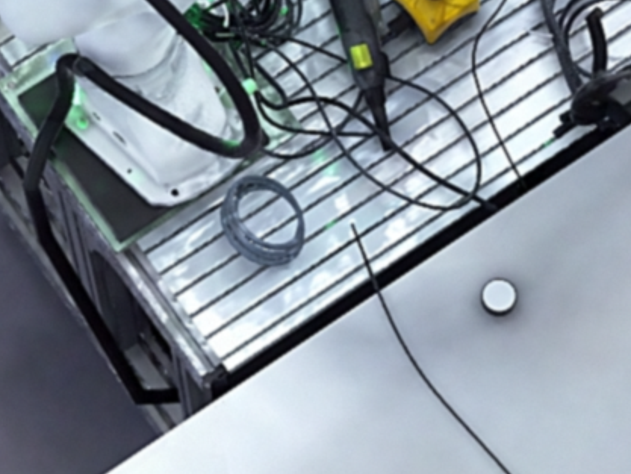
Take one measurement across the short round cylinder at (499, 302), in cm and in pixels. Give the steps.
Actual size ≈ 4.1 cm
Opposite edges: (499, 278), (499, 316)
Apparent size = 316 − 278 = 38 px
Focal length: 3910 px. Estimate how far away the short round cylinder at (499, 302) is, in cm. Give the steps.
Depth = focal length × actual size ÷ apparent size = 3910 × 4.1 ÷ 38 = 421.9 cm
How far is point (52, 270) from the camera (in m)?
4.968
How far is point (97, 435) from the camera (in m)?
5.045
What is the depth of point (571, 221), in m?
4.200
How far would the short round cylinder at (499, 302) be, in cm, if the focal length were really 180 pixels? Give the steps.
Depth = focal length × actual size ÷ apparent size = 180 × 4.1 ÷ 38 = 19.4 cm
